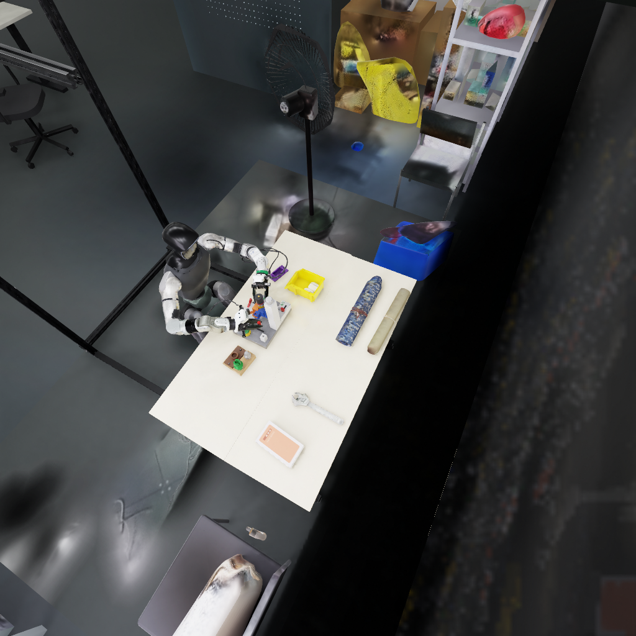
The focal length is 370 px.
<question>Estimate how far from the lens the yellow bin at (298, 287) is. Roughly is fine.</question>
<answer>1.8 metres</answer>
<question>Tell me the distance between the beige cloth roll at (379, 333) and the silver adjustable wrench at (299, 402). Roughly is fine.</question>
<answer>0.5 metres</answer>
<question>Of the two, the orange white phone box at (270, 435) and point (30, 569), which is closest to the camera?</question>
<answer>The orange white phone box at (270, 435)</answer>
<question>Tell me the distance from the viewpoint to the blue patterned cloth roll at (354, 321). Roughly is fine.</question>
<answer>1.8 metres</answer>
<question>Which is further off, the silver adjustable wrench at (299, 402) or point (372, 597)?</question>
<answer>Point (372, 597)</answer>
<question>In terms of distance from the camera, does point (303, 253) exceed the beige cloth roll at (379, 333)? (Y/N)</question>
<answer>Y</answer>
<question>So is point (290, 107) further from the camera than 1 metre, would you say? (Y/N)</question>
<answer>Y</answer>
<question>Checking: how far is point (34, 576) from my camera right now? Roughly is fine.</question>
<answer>1.9 metres</answer>
